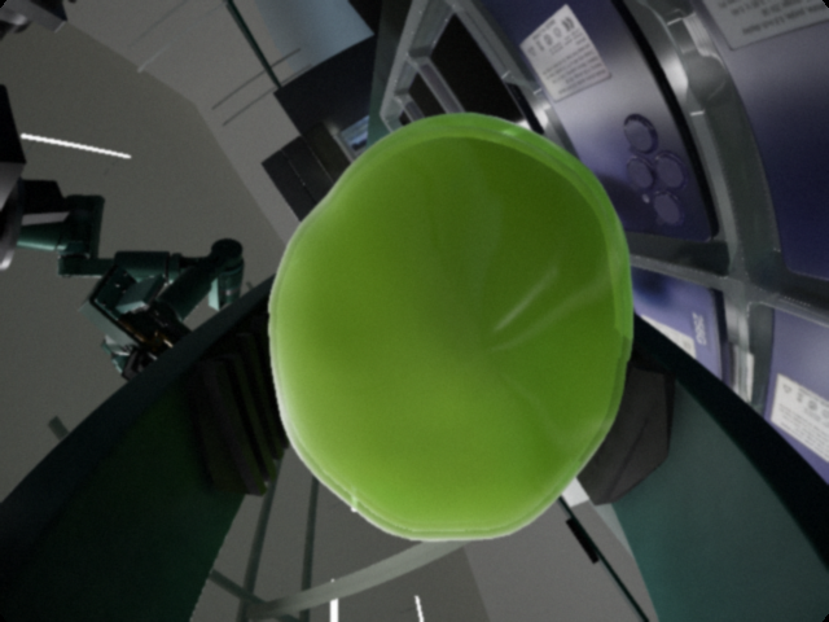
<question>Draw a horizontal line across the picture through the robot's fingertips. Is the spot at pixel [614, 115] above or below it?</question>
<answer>above</answer>
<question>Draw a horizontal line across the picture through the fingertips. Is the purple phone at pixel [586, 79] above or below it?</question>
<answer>above</answer>
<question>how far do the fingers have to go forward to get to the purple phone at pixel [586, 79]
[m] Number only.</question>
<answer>0.088</answer>
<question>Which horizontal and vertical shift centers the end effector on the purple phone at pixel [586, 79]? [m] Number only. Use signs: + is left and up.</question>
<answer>[-0.074, +0.083]</answer>
